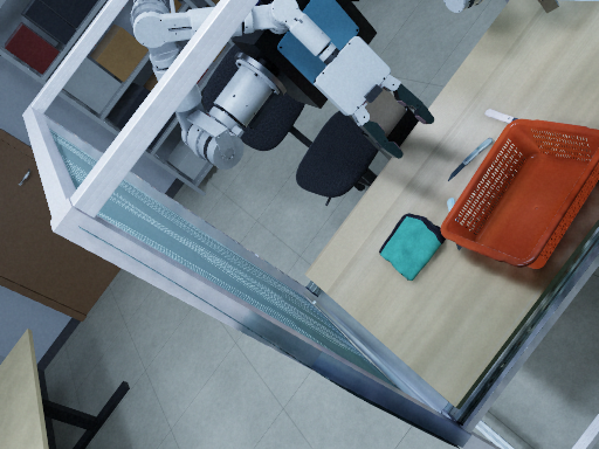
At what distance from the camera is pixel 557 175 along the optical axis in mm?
1333

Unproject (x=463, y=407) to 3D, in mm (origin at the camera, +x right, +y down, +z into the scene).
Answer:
(360, 401, 1220)

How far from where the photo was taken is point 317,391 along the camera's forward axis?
2.512m

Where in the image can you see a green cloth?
[408,244]

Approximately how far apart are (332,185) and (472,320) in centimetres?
118.8

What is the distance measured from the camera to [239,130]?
1.552 meters

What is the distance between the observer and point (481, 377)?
3.994ft

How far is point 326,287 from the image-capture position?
1686 mm

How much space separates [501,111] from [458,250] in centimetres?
44.3

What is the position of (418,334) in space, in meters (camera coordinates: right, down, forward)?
(0.293, 0.273, 1.375)

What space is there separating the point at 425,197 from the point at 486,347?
510 millimetres

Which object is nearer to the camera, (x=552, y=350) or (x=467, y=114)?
(x=467, y=114)

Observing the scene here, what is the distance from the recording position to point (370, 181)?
8.671ft

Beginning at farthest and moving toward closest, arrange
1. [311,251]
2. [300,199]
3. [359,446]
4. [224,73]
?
1. [300,199]
2. [311,251]
3. [224,73]
4. [359,446]

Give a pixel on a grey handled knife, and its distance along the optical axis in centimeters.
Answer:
[486,144], 152.9 centimeters

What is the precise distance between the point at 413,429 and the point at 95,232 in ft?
5.699

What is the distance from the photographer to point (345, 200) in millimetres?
3075

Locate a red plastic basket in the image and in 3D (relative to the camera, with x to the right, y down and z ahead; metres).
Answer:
[553, 186], at (0.605, -0.090, 1.324)

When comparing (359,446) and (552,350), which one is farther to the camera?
(359,446)

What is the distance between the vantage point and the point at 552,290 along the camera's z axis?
1.219 meters
